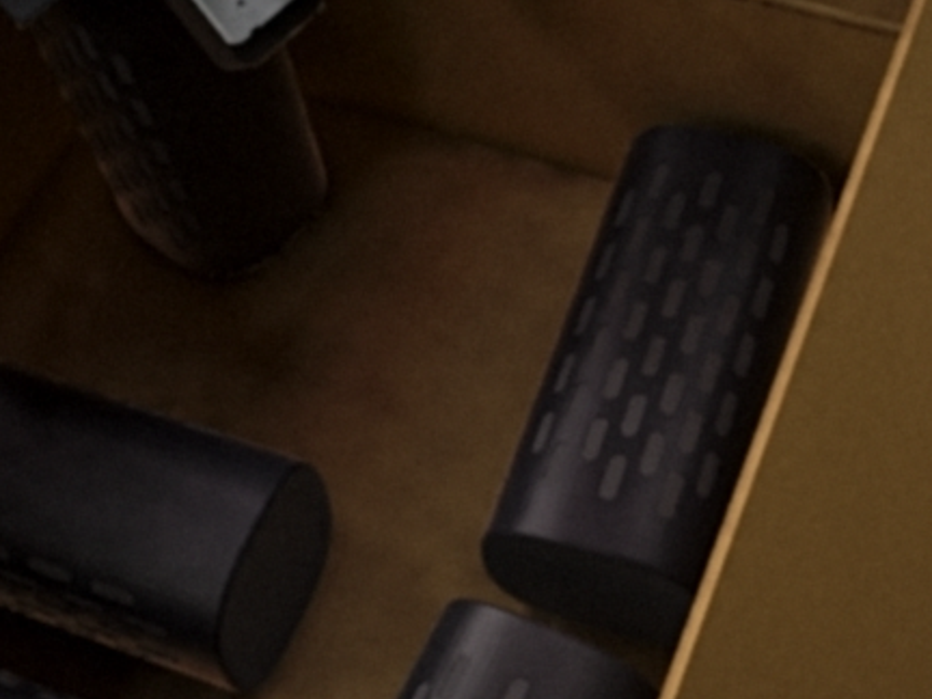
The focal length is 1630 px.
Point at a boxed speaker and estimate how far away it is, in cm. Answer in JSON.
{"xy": [180, 536], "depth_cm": 61.9}
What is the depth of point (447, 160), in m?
0.82
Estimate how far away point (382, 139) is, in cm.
82.4
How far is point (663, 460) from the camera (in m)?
0.63
